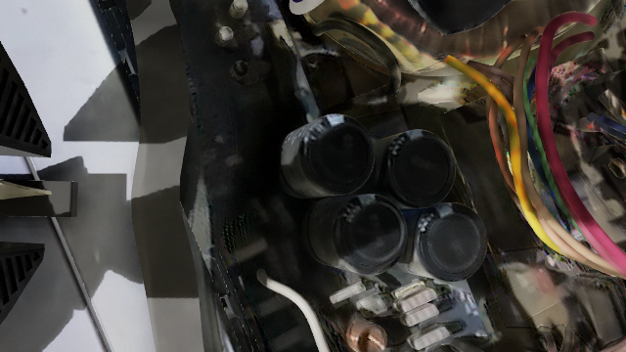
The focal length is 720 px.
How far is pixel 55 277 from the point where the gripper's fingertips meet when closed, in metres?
0.042

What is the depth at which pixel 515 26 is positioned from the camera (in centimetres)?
28.8

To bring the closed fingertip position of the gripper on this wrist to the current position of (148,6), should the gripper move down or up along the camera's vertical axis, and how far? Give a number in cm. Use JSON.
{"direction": "up", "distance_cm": 6.7}

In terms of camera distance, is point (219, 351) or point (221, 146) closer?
point (219, 351)

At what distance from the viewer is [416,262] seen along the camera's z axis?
277mm

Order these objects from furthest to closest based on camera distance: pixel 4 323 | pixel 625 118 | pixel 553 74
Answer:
pixel 553 74
pixel 625 118
pixel 4 323

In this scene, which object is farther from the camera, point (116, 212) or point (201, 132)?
point (201, 132)

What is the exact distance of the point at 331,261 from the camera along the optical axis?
28.3 centimetres

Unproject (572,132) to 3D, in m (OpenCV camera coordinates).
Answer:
(0.129, -0.022, 0.360)

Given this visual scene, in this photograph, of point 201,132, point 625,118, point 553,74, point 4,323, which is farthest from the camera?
point 553,74

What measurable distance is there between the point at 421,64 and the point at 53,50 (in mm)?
153

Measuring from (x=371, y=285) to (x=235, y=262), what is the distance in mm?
61

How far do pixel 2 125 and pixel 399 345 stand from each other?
0.206m

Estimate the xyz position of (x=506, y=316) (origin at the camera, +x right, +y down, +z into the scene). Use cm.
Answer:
(9.4, 6.8, 35.3)

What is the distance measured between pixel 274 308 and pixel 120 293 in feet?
0.279

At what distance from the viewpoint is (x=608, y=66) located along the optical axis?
367mm

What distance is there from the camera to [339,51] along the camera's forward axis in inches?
13.32

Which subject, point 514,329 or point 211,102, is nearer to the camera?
point 211,102

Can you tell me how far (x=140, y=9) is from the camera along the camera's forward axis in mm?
258

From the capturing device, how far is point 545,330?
344 mm

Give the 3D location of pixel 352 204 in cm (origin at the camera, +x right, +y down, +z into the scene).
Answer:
(1.4, 1.0, 26.3)

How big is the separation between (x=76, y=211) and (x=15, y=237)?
0.075ft

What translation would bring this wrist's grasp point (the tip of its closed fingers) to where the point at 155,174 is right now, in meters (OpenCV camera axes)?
(0.034, -0.007, 0.040)

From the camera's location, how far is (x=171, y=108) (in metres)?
0.240

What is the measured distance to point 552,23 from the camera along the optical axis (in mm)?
269

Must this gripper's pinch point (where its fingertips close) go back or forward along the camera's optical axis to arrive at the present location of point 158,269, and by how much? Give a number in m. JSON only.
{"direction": "forward", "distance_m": 0.039}

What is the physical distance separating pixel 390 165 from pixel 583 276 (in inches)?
5.56
